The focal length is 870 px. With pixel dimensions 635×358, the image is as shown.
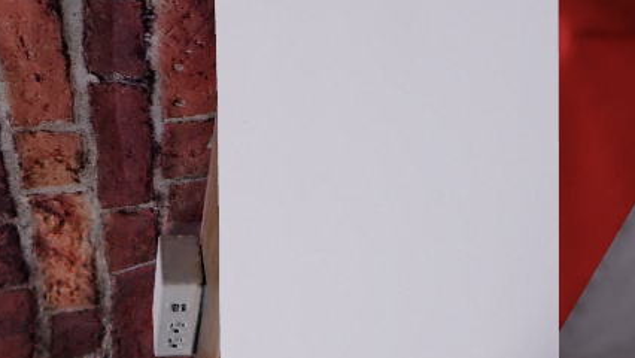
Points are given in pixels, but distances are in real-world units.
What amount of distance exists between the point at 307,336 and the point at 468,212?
0.272 feet

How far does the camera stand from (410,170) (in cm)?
12.1

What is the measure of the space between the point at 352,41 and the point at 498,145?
0.06 metres

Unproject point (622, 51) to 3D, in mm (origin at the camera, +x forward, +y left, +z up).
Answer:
(88, -31, 13)

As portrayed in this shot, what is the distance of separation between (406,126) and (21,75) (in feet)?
2.43

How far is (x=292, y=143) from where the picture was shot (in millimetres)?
189

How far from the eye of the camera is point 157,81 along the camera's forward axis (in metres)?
0.83

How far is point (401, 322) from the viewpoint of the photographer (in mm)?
125

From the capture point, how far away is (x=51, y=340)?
105.5cm

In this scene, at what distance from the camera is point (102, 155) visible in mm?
902

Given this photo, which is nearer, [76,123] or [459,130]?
[459,130]

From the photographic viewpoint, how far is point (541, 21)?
86 mm

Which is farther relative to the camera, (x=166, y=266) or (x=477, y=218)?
(x=166, y=266)

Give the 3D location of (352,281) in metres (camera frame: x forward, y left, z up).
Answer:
(0.148, -0.006, -0.017)

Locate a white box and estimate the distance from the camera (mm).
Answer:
[178,266], 937 mm

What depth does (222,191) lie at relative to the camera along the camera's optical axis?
11.15 inches

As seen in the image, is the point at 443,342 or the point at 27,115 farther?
the point at 27,115

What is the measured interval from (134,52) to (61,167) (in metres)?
0.17
